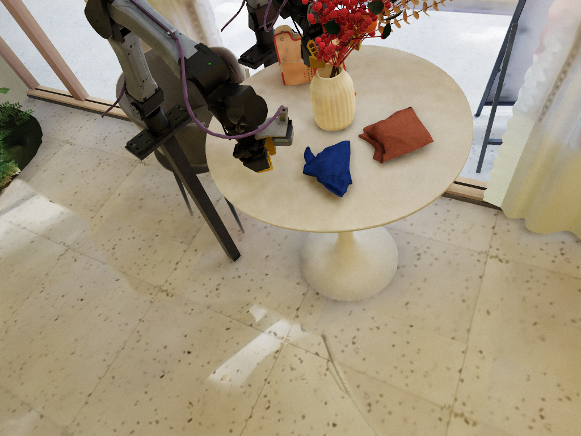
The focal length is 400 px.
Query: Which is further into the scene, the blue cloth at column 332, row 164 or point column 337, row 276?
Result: Point column 337, row 276.
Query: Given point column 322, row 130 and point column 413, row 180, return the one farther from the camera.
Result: Point column 322, row 130.
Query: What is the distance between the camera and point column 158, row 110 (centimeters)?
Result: 109.1 cm.
